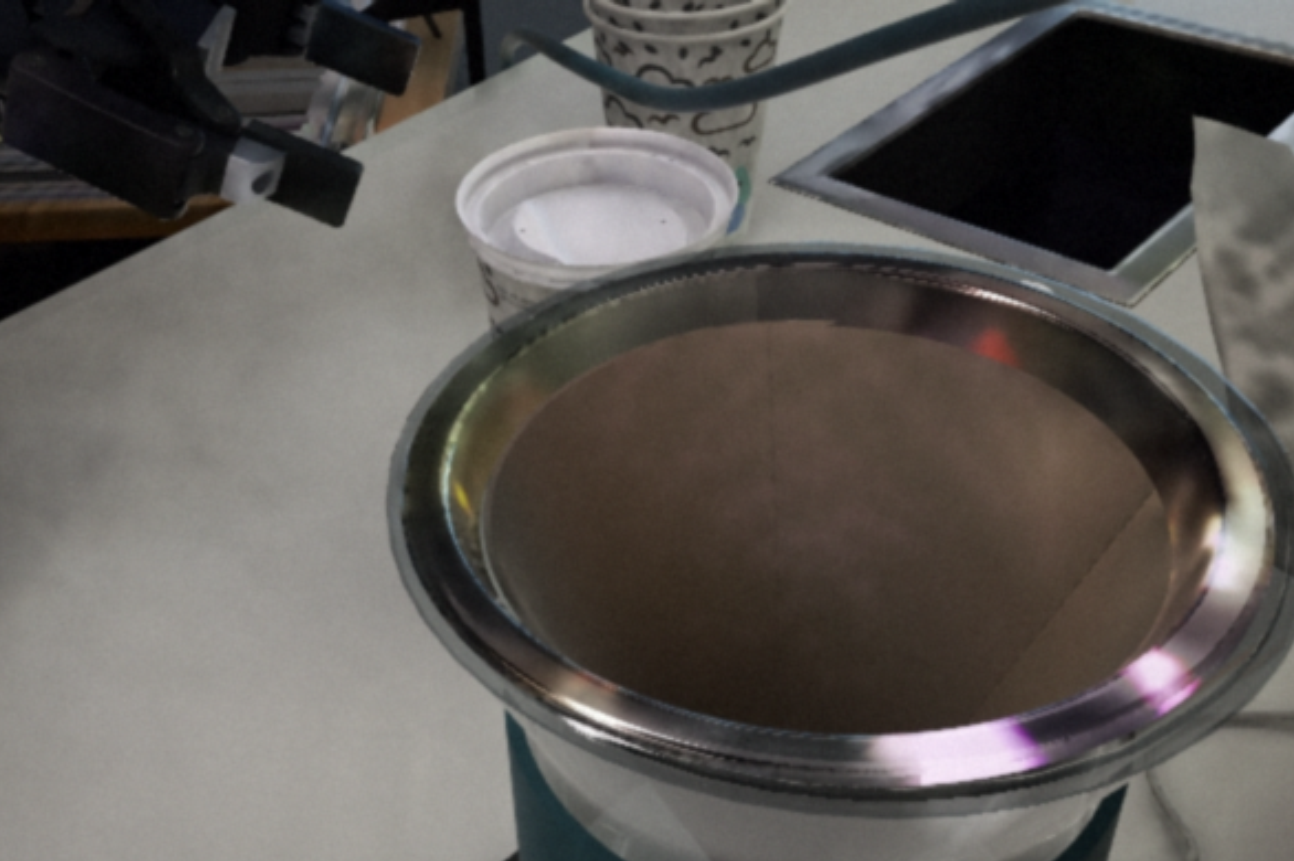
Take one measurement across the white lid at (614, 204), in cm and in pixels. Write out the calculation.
Actual span ≈ 9.3 cm
Edges: (457, 204), (734, 204)
Span in pixels = 734 − 457 = 277 px
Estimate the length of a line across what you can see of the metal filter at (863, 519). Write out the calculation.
Actual span ≈ 10.4 cm
Edges: (406, 519), (1273, 519)
Span in pixels = 1273 − 406 = 867 px
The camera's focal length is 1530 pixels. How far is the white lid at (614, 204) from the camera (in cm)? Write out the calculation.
Depth = focal length × actual span / span in pixels = 1530 × 9.3 / 277 = 51.4 cm
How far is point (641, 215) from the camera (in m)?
0.523
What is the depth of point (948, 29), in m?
0.378
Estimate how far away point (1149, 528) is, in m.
0.201
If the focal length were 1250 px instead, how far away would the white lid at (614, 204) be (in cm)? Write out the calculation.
Depth = focal length × actual span / span in pixels = 1250 × 9.3 / 277 = 42.0 cm
